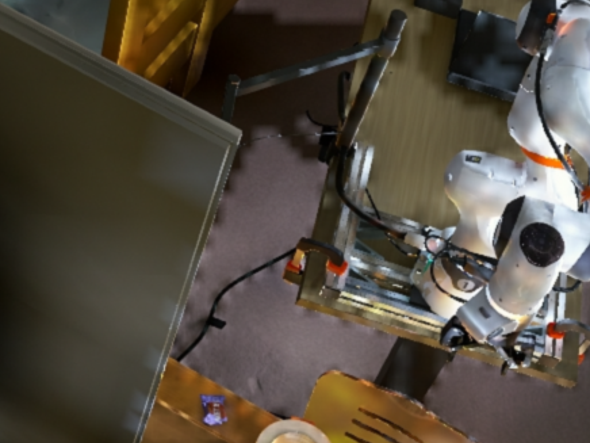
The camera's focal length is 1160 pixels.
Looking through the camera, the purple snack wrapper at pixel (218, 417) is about 6.9 ft away.
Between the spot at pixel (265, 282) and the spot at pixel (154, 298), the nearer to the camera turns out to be the spot at pixel (154, 298).
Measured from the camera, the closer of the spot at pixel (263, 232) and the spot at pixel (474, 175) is the spot at pixel (474, 175).
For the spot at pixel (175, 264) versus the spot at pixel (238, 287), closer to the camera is the spot at pixel (175, 264).
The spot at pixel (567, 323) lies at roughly 7.8 ft from the camera.
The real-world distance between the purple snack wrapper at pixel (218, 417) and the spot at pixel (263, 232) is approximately 4.2 ft.
